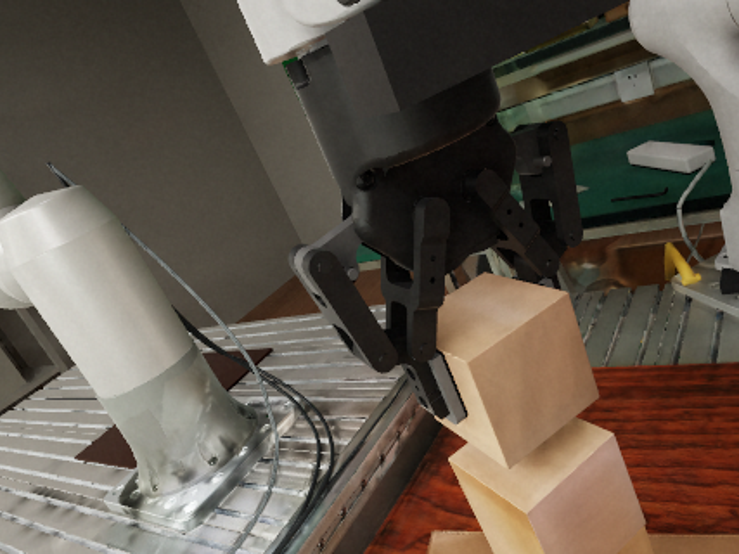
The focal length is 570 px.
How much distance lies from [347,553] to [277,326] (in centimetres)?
59.9

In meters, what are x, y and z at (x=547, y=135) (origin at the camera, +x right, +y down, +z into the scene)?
(0.079, -0.062, 0.252)

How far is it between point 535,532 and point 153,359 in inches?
21.45

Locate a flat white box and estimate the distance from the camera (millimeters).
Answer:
(668, 158), 1206 millimeters

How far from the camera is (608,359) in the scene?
73.8 centimetres

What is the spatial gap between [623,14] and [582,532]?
1.326 meters

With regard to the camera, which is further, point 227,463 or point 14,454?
point 14,454

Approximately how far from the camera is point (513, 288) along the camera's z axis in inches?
10.75

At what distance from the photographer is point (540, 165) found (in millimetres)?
256

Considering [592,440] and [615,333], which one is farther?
[615,333]

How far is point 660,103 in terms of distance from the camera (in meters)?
1.566

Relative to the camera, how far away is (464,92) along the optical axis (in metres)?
0.200

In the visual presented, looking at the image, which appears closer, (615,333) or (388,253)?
(388,253)

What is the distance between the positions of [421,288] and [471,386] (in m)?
0.048

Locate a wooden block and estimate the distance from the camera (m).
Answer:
(526, 359), 0.245 m

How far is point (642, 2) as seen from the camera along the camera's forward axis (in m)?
0.645

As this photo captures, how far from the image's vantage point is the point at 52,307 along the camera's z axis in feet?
2.121

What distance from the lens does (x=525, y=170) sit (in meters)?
0.262

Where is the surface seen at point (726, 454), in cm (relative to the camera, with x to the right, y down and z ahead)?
(33.0, 16.4, 52.3)
